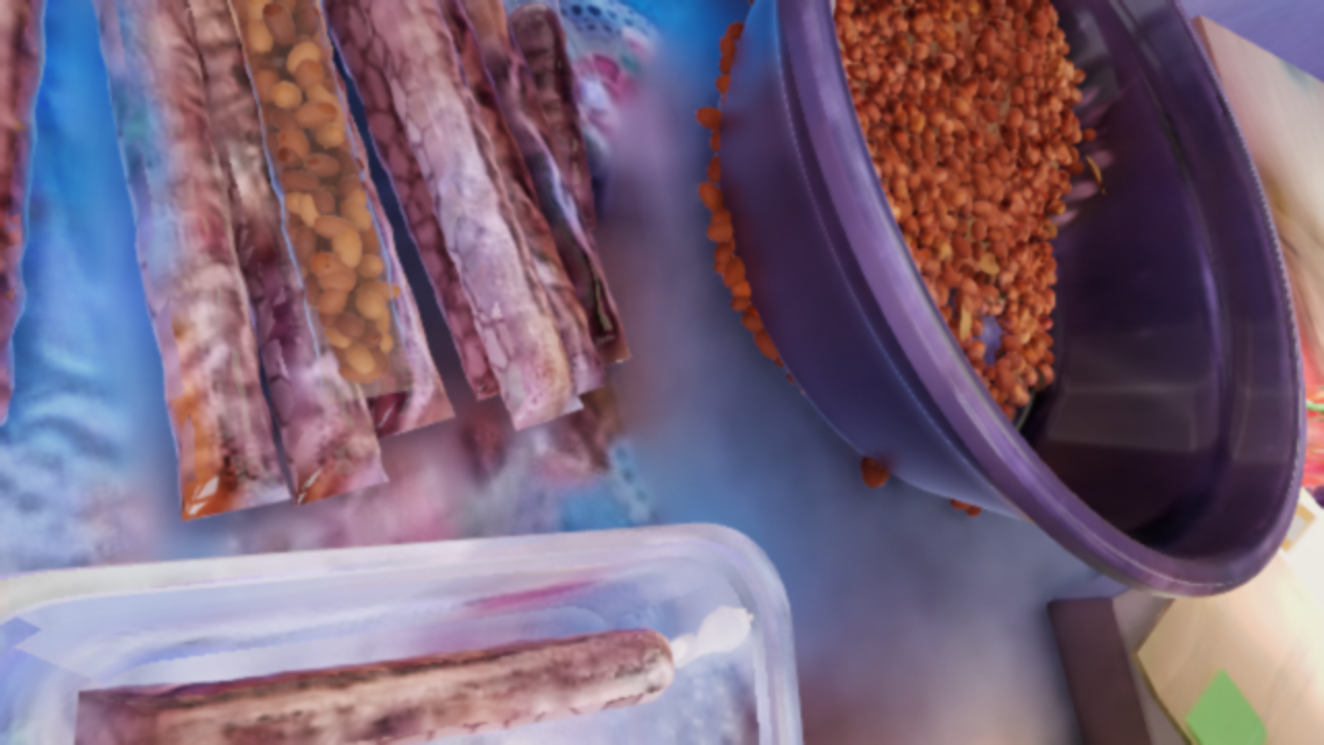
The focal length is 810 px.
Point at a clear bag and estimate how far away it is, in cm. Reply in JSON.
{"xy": [325, 216], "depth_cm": 19.4}
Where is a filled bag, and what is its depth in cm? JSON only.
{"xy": [522, 313], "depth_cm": 21.6}
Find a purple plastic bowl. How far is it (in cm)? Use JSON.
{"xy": [1196, 356], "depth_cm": 41.3}
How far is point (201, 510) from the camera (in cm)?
18.4
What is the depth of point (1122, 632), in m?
0.368
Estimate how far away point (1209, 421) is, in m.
0.388
